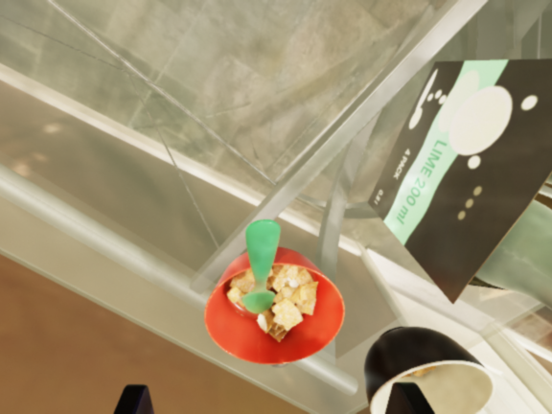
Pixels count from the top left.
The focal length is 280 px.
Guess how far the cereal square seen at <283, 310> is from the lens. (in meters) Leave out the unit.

0.270

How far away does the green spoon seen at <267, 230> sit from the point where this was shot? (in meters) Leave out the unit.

0.177

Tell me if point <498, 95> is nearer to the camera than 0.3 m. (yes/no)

Yes

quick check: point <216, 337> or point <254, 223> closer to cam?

point <254, 223>

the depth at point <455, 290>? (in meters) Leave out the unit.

0.158

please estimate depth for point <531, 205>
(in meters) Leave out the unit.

0.151

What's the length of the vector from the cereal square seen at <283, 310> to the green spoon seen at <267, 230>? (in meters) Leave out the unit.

0.126

